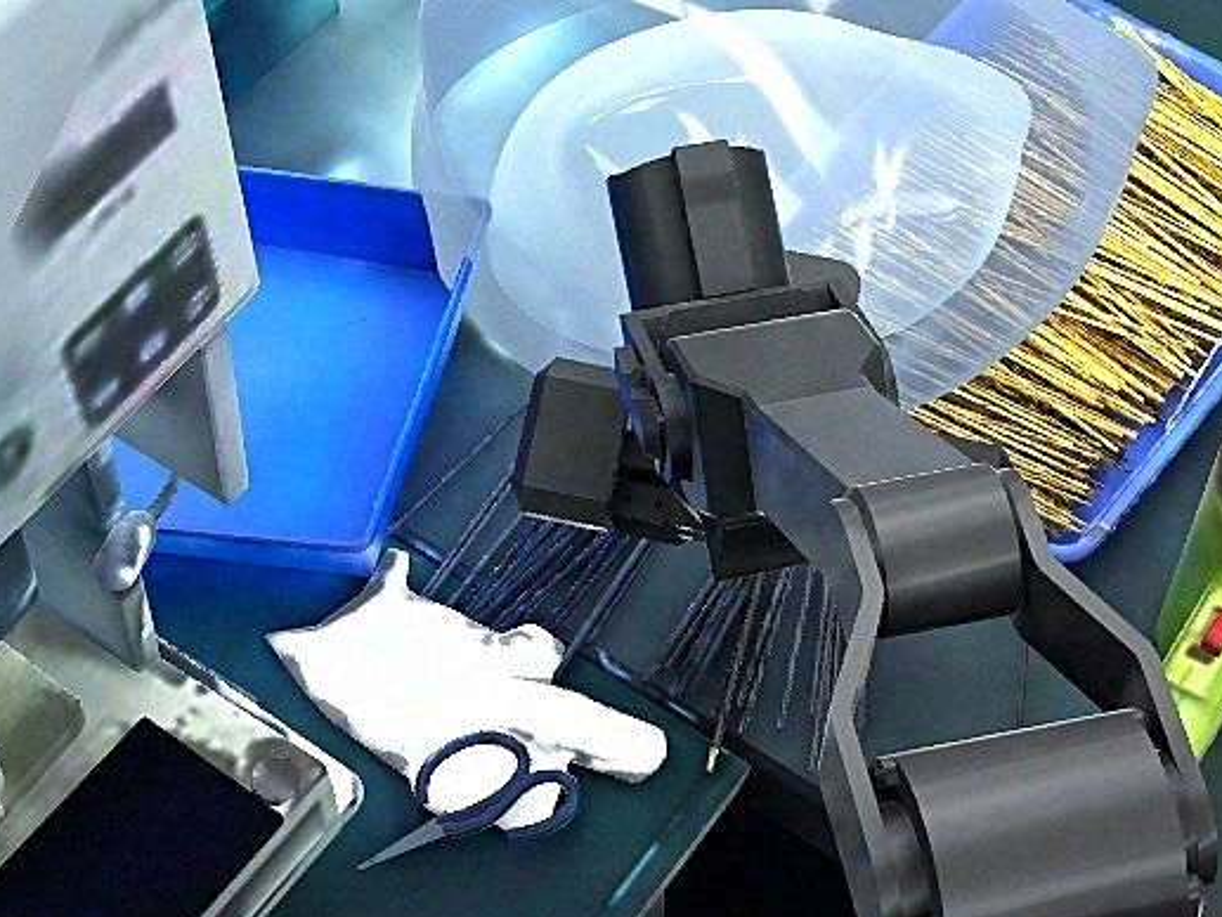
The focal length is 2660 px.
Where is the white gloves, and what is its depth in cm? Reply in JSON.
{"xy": [419, 660], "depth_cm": 110.4}
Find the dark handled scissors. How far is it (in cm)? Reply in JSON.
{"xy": [516, 783], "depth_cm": 107.0}
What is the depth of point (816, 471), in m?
0.712
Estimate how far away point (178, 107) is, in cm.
71.1
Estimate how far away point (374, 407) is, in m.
1.188
